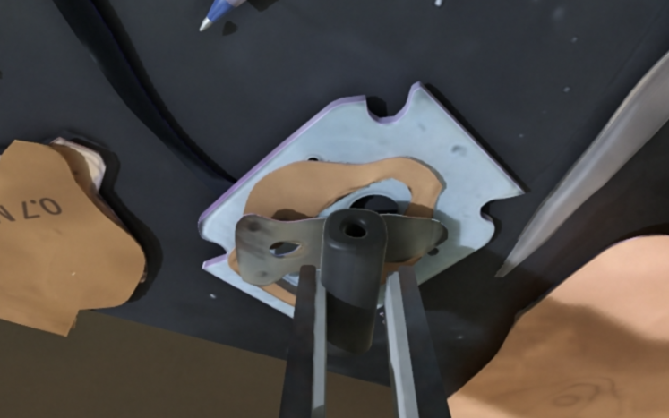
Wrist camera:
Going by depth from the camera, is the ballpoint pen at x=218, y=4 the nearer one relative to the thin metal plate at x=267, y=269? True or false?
true

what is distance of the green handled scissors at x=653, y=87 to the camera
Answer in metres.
0.125

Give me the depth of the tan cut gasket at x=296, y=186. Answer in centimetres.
14.2

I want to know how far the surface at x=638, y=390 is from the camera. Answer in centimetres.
21.8

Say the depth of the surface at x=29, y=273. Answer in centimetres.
17.1

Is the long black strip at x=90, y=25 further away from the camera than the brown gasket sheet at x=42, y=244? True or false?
false

